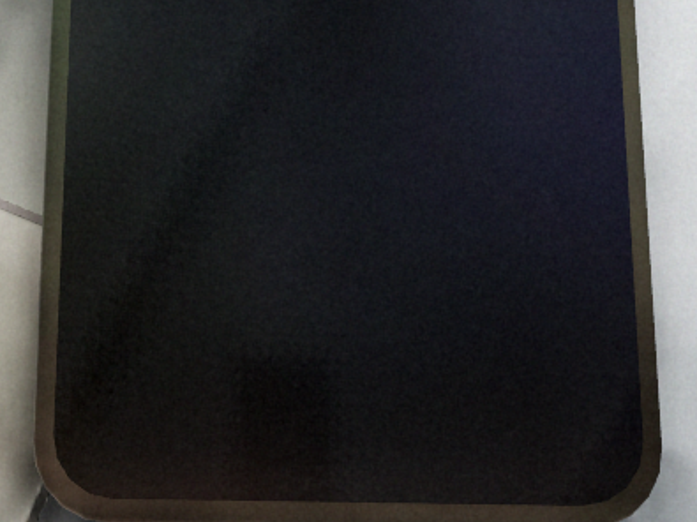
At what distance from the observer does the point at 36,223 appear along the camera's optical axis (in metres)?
0.130

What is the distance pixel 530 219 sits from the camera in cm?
12.4

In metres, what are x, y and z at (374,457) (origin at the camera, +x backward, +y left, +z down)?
(-0.119, -0.003, 0.023)

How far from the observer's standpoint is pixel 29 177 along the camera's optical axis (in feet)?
0.430

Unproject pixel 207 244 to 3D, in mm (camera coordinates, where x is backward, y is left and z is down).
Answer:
(-121, 18, -2)

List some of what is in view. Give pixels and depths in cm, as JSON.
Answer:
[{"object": "black phone", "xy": [320, 94], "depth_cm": 12.5}]

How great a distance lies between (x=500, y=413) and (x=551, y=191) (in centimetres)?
2.8

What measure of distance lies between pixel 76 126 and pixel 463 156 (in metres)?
0.049

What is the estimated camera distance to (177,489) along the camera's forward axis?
0.117 meters

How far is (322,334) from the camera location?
12.1cm

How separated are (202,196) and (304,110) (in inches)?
0.67

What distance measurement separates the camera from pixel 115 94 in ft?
0.403

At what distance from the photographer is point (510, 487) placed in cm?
12.0

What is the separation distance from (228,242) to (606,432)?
1.99 inches

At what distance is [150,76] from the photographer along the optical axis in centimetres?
12.3
